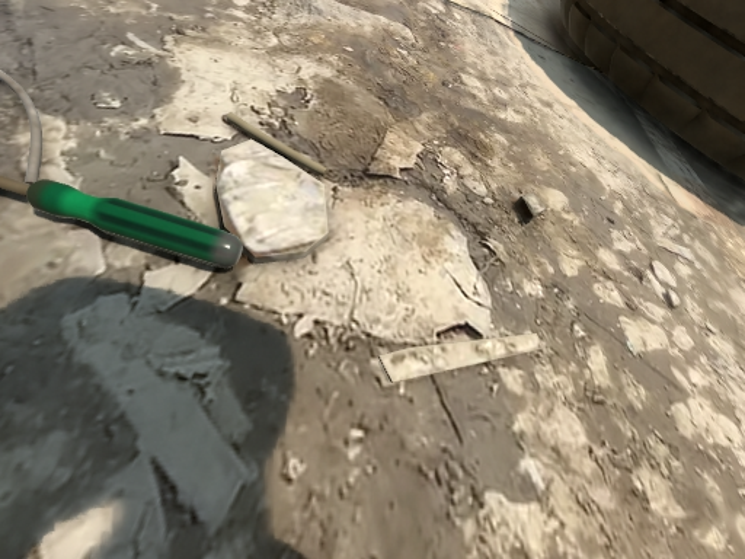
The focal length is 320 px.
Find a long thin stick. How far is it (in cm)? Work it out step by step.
Location: (232, 120)
Edge pixels: (227, 115), (325, 174)
Apparent size = √((325 - 227)² + (174 - 115)²) = 114 px
Real size ≈ 9.3 cm
Depth = focal length · real size / apparent size = 320 · 9.3 / 114 = 26.1 cm
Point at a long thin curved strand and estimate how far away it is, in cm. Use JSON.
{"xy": [26, 101], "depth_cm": 21.1}
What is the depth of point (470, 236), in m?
0.280
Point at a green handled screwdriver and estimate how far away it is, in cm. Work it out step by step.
Location: (173, 232)
Edge pixels: (114, 235), (125, 201)
Apparent size = √((125 - 114)² + (235 - 201)²) = 36 px
Real size ≈ 2.0 cm
Depth = focal length · real size / apparent size = 320 · 2.0 / 36 = 17.8 cm
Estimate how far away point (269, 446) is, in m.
0.156
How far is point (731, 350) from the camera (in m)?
0.306
